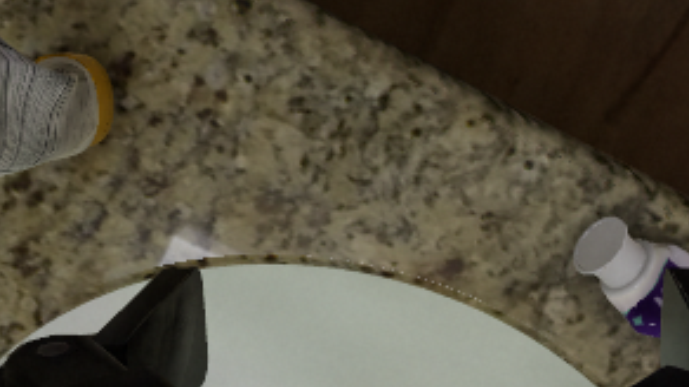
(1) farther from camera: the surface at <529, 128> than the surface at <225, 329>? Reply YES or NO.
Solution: NO
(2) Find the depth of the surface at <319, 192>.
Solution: 442 mm
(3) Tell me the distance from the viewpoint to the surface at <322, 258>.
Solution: 447 mm
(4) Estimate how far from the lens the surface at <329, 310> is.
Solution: 554 mm
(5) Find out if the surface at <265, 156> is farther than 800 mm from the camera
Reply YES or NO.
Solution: NO
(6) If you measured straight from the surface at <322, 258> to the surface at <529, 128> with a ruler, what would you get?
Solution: 119 mm
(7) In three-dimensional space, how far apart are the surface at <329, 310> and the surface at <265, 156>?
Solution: 145 mm
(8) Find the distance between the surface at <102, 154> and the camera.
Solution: 444 mm
